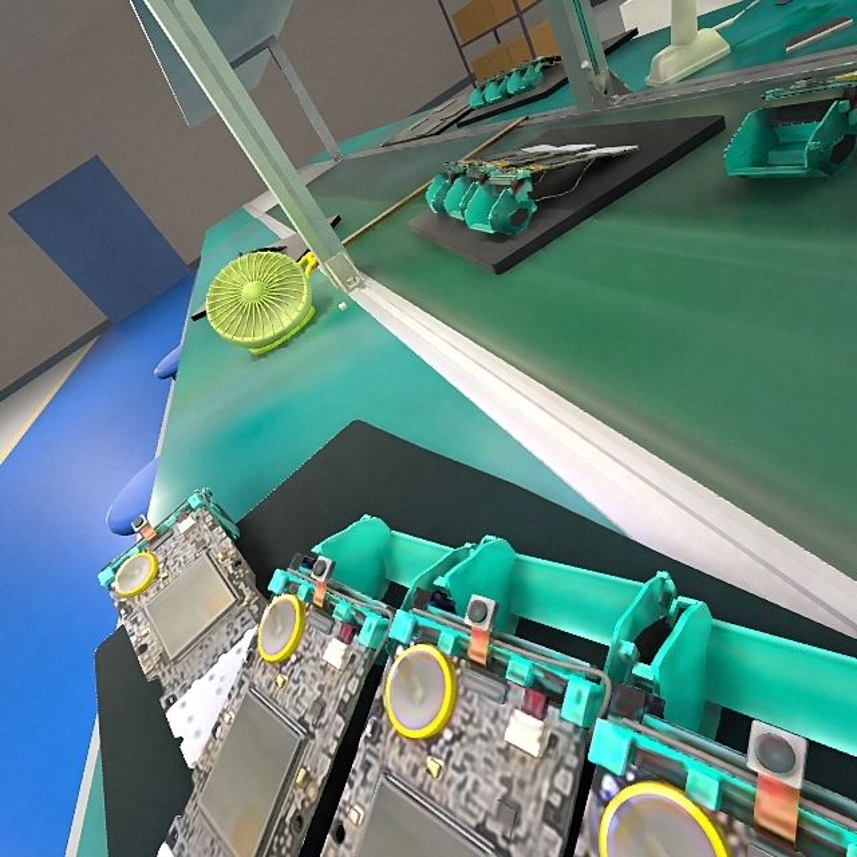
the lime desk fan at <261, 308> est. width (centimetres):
13.8
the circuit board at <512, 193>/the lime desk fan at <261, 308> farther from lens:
lime desk fan
